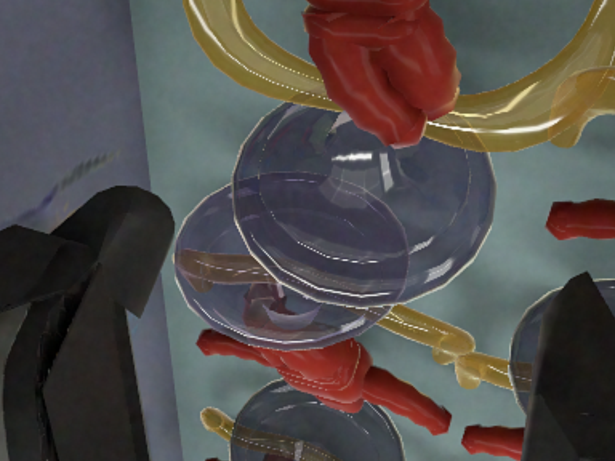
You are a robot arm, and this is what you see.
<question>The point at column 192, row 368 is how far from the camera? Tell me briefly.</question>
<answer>About 250 mm from the camera.</answer>
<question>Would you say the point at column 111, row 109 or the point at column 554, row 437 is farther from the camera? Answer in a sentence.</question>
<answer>My answer is the point at column 111, row 109.</answer>
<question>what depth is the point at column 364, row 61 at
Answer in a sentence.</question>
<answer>The camera is 124 mm from the point at column 364, row 61.</answer>
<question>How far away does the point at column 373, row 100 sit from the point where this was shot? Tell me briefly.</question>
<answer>126 mm from the camera.</answer>
